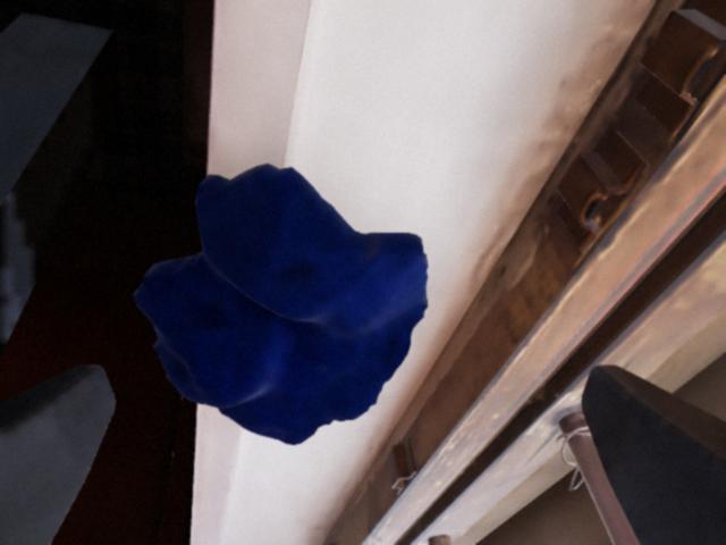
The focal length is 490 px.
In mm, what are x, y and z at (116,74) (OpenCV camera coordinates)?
(-455, -365, 898)

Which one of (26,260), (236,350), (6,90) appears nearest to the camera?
(236,350)

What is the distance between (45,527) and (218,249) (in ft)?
0.26

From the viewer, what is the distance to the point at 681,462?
0.06 m

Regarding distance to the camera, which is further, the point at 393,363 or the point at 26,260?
the point at 26,260

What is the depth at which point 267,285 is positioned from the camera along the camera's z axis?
134mm

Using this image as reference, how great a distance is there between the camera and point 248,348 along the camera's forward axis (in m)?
0.16

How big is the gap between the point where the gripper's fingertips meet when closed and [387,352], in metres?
0.09

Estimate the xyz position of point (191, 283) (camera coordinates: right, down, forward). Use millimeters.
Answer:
(-54, 3, 153)

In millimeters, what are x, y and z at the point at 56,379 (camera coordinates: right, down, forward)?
(-50, 18, 80)

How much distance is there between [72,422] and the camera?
0.08 meters

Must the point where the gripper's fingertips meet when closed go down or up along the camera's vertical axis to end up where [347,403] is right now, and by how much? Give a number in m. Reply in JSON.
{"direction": "down", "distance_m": 0.032}

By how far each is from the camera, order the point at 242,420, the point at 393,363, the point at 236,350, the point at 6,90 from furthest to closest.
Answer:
the point at 6,90 → the point at 242,420 → the point at 393,363 → the point at 236,350

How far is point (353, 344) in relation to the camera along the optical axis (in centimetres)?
17.0

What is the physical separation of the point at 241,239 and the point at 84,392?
0.200 feet

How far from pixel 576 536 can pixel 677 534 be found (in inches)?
10.87

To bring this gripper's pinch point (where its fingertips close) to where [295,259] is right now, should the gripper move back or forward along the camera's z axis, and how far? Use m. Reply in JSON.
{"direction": "forward", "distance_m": 0.040}

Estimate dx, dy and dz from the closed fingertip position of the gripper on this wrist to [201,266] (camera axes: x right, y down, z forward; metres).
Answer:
(-0.047, -0.021, 0.060)

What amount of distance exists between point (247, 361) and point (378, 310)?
0.05 m

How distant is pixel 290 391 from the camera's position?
18.8 centimetres

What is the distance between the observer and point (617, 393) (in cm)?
7.8

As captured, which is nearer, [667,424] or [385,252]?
[667,424]

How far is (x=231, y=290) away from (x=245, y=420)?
0.08m

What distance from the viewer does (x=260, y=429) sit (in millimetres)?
209

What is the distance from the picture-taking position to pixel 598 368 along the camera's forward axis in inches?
3.33

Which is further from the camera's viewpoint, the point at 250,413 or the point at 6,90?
the point at 6,90

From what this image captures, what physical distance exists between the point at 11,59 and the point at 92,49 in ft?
0.39
